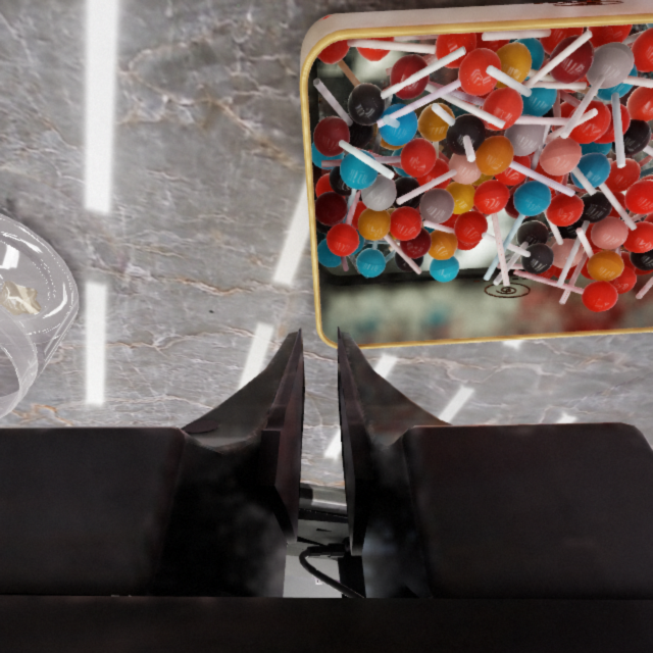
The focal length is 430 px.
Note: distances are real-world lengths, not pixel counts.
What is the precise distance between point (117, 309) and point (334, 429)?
0.16 m

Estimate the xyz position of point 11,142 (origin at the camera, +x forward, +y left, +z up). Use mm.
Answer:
(176, 128, 75)

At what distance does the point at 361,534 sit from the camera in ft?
0.32

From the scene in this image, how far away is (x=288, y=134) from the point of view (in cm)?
17.9

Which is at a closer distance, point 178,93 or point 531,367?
point 178,93

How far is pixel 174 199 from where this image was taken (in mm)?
194

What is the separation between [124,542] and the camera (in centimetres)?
3.3

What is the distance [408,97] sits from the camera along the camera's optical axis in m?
0.15

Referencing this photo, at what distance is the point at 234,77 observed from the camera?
0.17m

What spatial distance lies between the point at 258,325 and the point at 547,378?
190 mm

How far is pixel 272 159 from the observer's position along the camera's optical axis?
18.5 cm

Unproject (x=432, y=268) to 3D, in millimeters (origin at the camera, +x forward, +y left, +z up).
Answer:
(204, -50, 27)

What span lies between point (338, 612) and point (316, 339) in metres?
0.23

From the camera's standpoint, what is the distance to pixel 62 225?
0.20 meters

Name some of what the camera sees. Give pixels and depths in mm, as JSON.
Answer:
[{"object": "lollipop", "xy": [498, 196], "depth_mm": 171}]

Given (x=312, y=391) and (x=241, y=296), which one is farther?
(x=312, y=391)

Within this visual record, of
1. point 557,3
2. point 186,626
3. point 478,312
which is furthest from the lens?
point 478,312

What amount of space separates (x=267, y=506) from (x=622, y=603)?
0.218 ft
